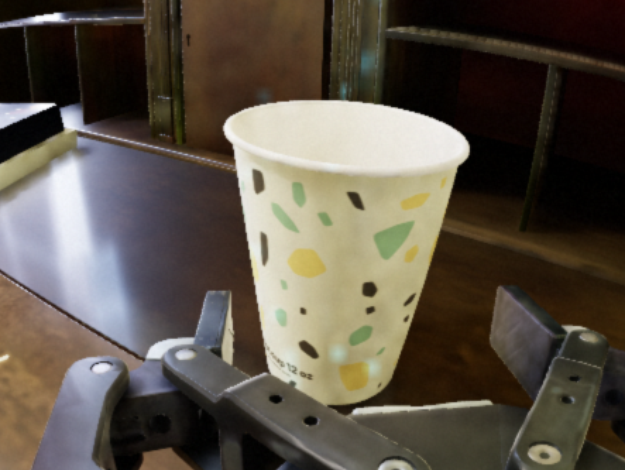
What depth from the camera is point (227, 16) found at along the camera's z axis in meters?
0.419

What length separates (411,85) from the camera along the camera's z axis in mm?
432

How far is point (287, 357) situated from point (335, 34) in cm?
26.6

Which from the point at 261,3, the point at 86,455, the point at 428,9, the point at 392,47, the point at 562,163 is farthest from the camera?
the point at 562,163

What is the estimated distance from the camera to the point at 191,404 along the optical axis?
0.109 meters

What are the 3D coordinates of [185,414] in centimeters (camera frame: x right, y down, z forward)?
(-2.8, 4.0, 10.9)

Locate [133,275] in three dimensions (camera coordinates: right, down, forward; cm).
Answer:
(-10.6, 2.4, 29.7)

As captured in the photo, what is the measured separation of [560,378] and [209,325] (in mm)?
86

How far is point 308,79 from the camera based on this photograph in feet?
1.335

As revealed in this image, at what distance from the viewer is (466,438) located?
0.089 m

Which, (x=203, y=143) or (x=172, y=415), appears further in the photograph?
(x=203, y=143)

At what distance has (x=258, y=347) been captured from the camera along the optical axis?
0.247m

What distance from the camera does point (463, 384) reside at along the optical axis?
0.229 metres

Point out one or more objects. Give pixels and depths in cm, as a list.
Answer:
- white patterned coffee cup (361, 227): 16.4 cm
- cream book (68, 140): 49.4 cm

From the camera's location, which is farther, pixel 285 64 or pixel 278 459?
pixel 285 64

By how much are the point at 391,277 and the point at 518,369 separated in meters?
0.054

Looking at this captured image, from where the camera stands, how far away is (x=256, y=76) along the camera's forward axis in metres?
0.430

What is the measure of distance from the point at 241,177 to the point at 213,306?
5.7cm
